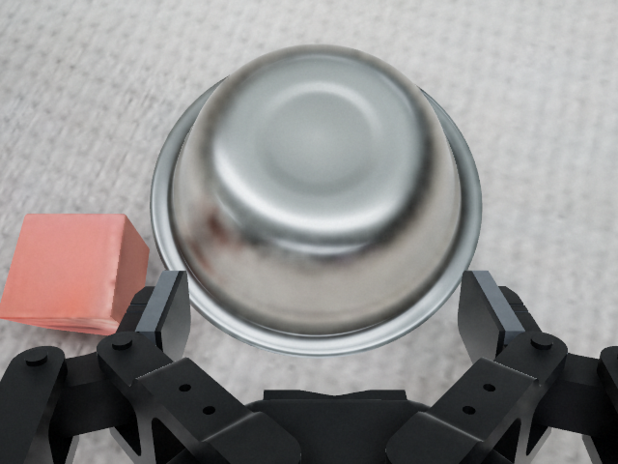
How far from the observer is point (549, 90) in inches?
10.47

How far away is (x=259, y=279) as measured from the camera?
0.207 metres

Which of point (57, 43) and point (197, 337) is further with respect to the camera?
point (57, 43)

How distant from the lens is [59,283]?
19.6 cm

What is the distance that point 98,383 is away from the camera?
142mm

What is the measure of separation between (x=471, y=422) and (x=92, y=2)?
255 mm

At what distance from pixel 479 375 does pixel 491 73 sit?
0.584ft

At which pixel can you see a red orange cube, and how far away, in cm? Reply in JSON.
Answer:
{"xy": [81, 261], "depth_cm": 19.9}

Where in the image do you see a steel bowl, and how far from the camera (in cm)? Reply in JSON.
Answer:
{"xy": [327, 241], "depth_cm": 19.4}

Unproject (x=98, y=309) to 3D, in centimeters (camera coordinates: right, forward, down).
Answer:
(-6.7, 19.3, 2.5)

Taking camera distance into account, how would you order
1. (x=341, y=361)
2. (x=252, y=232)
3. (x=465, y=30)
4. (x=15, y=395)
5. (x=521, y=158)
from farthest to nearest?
(x=465, y=30) → (x=521, y=158) → (x=341, y=361) → (x=252, y=232) → (x=15, y=395)

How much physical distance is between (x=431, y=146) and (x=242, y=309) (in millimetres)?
89

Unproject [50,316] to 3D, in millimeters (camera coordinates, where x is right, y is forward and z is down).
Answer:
(-82, 192, 27)

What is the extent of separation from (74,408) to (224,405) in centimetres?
4.5

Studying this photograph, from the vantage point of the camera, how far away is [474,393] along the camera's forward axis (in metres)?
0.122

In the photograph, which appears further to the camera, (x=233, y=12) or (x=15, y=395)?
(x=233, y=12)

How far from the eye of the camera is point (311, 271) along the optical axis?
0.198 meters

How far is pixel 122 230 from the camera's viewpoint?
0.203 meters

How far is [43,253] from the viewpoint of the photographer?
0.200 metres
